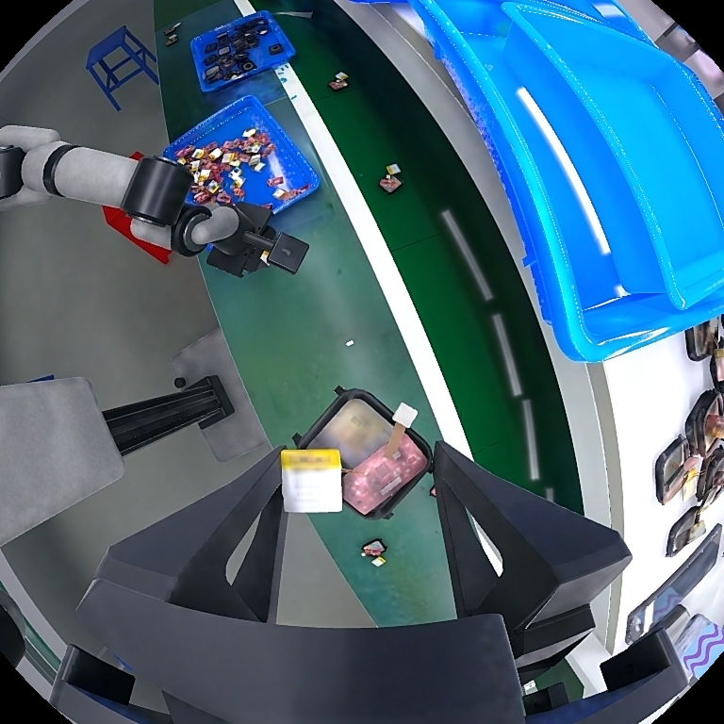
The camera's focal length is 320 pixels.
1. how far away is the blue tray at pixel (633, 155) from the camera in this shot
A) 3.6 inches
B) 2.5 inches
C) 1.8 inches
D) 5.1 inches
D) 5.1 inches
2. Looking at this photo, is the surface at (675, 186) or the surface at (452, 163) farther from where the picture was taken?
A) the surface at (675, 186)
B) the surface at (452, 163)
B) the surface at (452, 163)
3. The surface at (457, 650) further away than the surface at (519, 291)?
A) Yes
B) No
B) No
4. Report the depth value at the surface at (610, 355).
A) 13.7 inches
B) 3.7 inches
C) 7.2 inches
B) 3.7 inches
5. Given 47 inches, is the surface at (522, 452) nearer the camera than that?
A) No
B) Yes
B) Yes
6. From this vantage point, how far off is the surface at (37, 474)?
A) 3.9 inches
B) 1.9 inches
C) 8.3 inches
C) 8.3 inches
